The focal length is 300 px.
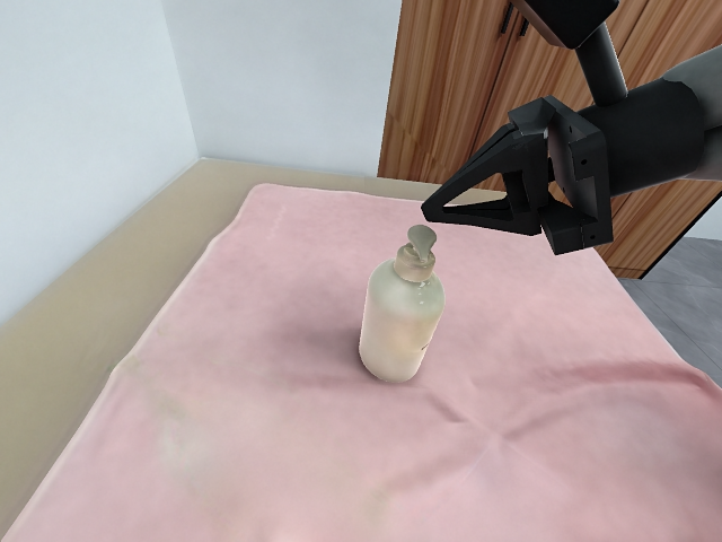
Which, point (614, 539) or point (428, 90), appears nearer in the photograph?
point (614, 539)

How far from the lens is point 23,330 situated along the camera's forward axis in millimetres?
330

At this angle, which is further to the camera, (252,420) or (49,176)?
(49,176)

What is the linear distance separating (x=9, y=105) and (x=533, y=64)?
1.432 m

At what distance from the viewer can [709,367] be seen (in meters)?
1.354

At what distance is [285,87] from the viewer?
643 millimetres

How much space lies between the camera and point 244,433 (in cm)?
27.4

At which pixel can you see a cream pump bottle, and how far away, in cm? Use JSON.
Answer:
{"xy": [389, 338], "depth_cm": 27.7}

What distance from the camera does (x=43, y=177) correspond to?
369 mm

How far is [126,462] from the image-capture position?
9.75 inches

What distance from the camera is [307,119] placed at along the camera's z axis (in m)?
0.683

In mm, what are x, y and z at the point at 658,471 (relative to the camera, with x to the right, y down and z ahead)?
(282, 190, 286)

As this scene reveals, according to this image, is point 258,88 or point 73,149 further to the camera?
point 258,88

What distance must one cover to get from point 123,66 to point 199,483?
60.4cm

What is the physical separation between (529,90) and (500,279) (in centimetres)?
110.8

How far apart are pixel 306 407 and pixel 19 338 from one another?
320 mm

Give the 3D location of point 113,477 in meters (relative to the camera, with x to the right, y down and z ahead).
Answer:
(-0.197, 0.164, 0.240)

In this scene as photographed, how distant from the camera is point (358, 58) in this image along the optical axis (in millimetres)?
609
